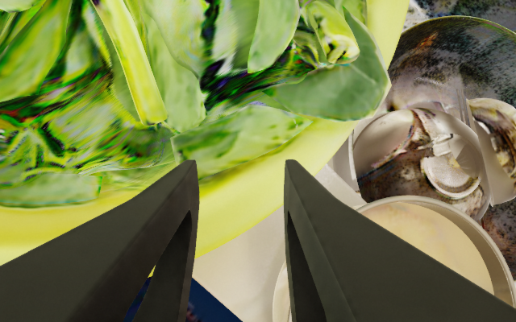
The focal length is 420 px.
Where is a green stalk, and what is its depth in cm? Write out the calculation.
Location: (136, 68)
Edge pixels: (121, 63), (145, 53)
Size in the image = sqrt((145 - 121)**2 + (63 - 53)**2) = 26 px
True size ~ 1.0 cm
Depth = focal length * true size / size in the image = 420 * 1.0 / 26 = 16.2 cm
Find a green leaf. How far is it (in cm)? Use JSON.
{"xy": [344, 103], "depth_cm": 17.9}
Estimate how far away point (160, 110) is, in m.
0.177
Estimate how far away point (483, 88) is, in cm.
55.7
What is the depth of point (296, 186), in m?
0.088
